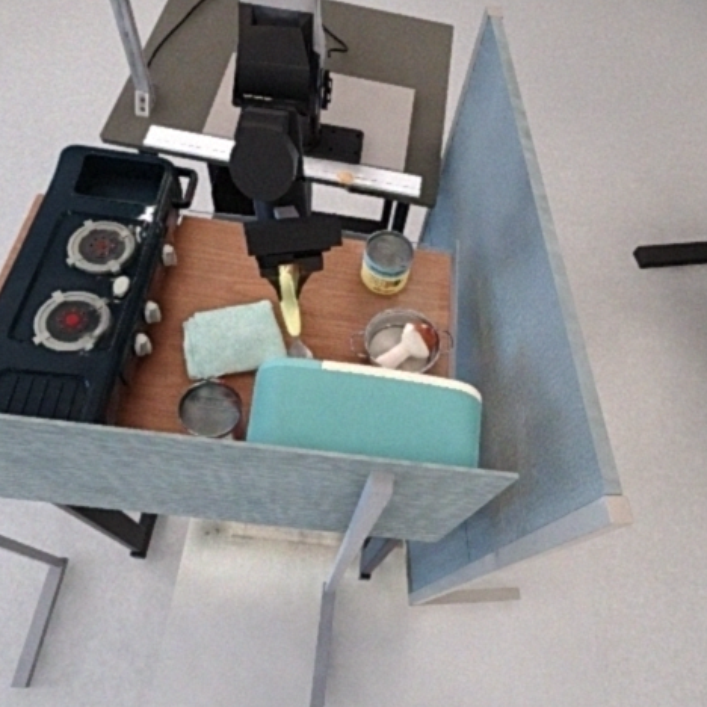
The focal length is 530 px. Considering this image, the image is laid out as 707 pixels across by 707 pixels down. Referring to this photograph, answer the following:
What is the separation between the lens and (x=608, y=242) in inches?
72.95

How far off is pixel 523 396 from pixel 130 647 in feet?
3.392

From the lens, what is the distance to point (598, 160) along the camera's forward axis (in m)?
2.056

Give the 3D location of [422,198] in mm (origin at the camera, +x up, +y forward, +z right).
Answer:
(241, 868, 110)

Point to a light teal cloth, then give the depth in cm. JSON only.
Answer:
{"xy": [218, 349], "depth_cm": 68.0}

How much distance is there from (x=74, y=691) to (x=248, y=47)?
122.8 centimetres

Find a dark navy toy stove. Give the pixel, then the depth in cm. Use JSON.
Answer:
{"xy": [104, 259], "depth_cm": 69.1}

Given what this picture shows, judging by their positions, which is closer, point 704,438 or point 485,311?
point 485,311

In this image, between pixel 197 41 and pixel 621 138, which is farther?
pixel 621 138

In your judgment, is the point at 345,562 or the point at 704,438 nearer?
the point at 345,562

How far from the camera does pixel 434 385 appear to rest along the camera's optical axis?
1.712 feet

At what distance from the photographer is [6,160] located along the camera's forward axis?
1772 mm

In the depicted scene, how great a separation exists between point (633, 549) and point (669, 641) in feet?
0.734

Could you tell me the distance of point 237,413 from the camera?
0.572 meters

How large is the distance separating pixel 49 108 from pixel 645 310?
6.838ft

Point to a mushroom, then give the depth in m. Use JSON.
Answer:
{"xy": [416, 345], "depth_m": 0.676}

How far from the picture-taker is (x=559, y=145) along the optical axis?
207.5 centimetres

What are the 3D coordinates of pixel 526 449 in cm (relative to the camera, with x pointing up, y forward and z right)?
(-11.1, 59.7, 19.9)

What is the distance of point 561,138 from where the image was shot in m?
2.097

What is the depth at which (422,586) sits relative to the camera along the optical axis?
1.086 m
